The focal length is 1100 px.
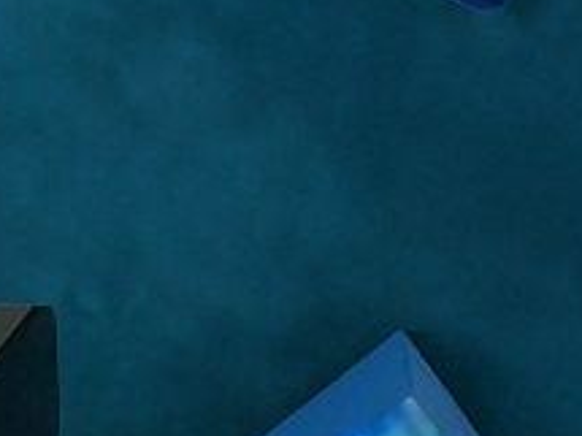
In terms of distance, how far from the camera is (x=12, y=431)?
135mm

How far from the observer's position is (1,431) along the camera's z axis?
131 mm

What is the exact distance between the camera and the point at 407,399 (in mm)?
245

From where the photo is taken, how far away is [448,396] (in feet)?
0.941

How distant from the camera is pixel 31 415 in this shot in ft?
0.467

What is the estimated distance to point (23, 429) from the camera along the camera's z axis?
0.139m
